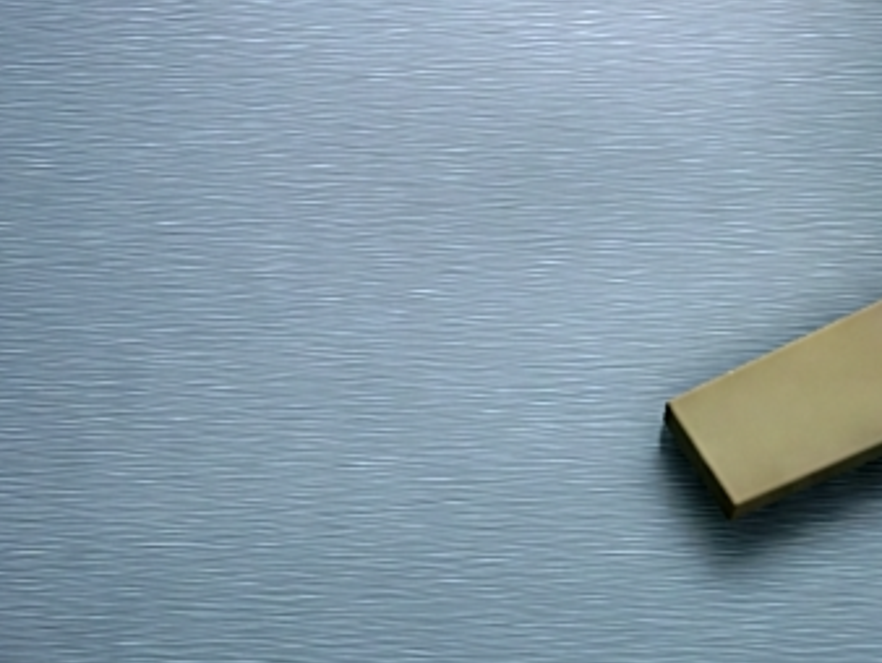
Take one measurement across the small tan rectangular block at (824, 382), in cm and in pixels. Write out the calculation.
True size ≈ 3.1 cm
Edges: (803, 336), (863, 464)
Size in the image = √((863 − 803)² + (464 − 336)²) = 141 px
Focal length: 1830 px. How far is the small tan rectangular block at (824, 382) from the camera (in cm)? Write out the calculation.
Distance from the camera = focal length × true size / size in the image = 1830 × 3.1 / 141 = 40.2 cm
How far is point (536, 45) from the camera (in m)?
0.45
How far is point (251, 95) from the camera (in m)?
0.44
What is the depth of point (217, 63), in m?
0.45
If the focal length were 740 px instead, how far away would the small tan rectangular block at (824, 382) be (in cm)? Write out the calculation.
Distance from the camera = focal length × true size / size in the image = 740 × 3.1 / 141 = 16.3 cm
